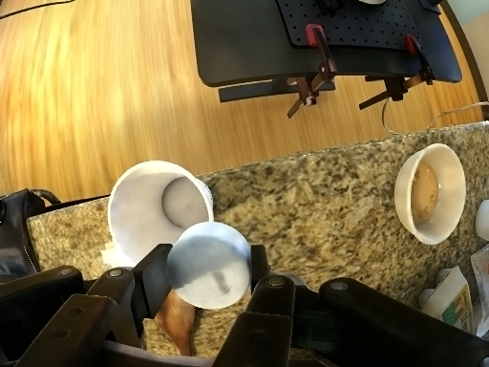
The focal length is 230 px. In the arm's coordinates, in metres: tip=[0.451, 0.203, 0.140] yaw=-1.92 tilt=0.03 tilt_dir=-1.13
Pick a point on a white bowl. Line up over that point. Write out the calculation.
White bowl: pixel (445, 217)
Where the gripper would land: (227, 210)
Gap right in the picture ≈ 0.312 m
Gap up in the picture ≈ -0.014 m
Picture right, in the arm's axes = (cos(yaw), sin(yaw)) = (cos(-1.92), sin(-1.92)) = (-0.342, -0.940)
Picture up, in the arm's axes = (-sin(yaw), cos(yaw)) = (0.940, -0.342)
Move = gap right × picture right + gap up × picture up = 0.312 × (-0.342, -0.940) + (-0.014) × (0.940, -0.342) = (-0.120, -0.288) m
Target = tip + move = (0.451, 0.203) + (-0.120, -0.288) = (0.331, -0.085) m
Length of the move = √((-0.120)² + (-0.288)²) = 0.312 m
Lined up to begin with (within 0.02 m)? 0.312 ≥ 0.02, so no
